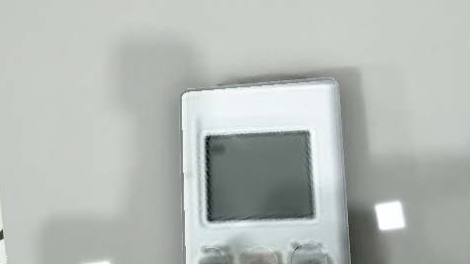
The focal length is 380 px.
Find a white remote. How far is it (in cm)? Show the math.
Pixel: (289, 169)
Edge pixels: (181, 193), (345, 188)
Span in the image = √((345 - 181)² + (193 - 188)²) = 164 px
Physical span ≈ 5.3 cm
Distance from the camera = focal length · physical span / span in the image = 380 · 5.3 / 164 = 12.3 cm
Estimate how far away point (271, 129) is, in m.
0.125
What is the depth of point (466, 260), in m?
0.140
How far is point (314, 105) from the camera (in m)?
0.125
